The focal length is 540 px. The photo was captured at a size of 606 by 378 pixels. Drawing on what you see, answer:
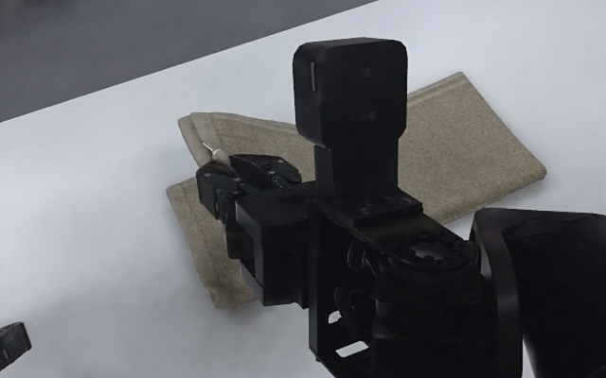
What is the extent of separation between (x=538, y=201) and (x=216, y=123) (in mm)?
363

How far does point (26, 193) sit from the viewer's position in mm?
673

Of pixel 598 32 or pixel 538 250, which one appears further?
pixel 598 32

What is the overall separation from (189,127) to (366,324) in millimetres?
276

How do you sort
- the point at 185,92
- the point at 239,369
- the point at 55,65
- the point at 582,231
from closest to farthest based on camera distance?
1. the point at 582,231
2. the point at 239,369
3. the point at 185,92
4. the point at 55,65

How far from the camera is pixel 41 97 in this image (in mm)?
1804

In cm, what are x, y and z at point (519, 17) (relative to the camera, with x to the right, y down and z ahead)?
(29.1, -23.1, 72.5)

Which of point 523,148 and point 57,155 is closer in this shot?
point 523,148

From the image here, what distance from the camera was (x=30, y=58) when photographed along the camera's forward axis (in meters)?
1.898

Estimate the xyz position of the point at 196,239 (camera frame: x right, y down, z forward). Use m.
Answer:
(-0.118, 0.056, 0.595)

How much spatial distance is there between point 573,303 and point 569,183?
427 mm

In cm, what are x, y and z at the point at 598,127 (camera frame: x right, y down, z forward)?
(34.9, -7.3, 63.5)

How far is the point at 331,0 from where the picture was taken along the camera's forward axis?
6.163 ft

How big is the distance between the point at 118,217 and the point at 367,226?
0.472 m

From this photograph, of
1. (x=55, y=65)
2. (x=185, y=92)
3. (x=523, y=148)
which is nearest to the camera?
(x=523, y=148)

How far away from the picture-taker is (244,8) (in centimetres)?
190.3

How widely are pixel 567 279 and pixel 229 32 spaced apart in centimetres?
175.7

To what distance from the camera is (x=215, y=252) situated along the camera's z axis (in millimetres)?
586

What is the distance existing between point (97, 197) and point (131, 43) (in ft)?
4.493

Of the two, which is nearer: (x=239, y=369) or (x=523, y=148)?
(x=239, y=369)

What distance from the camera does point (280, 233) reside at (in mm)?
298

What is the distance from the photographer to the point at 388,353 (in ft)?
0.747

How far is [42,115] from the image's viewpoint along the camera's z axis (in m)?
0.729
